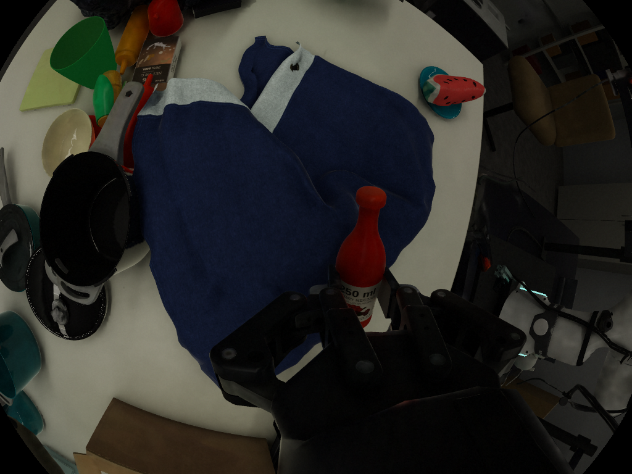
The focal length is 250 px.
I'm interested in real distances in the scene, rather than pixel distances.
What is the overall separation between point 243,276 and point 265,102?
0.192 m

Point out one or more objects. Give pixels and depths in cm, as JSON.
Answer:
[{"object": "black pot", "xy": [99, 216], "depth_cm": 20.3}, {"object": "red ketchup bottle", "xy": [368, 247], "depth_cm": 13.6}, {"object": "green cup", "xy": [100, 62], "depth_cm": 14.6}]

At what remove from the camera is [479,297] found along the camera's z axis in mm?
437

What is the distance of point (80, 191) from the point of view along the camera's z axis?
17.4cm

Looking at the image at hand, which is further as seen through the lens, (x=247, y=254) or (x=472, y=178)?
(x=472, y=178)

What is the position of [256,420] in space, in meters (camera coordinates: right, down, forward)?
(-0.084, 0.260, 0.274)

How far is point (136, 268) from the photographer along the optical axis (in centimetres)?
22.4

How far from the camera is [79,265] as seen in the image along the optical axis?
163mm

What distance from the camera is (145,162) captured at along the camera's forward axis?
0.546 ft

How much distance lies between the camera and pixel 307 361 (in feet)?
0.956

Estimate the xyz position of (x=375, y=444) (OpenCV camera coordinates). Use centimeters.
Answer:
(1.0, 3.6, 3.1)

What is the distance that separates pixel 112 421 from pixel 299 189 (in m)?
0.362

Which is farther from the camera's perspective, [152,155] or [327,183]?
[327,183]

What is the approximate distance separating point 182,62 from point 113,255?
247 millimetres

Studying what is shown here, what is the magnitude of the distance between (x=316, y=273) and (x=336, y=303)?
81 mm

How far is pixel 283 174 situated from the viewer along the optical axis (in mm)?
191

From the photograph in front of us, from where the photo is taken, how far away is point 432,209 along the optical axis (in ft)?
1.112

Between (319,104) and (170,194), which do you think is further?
(319,104)
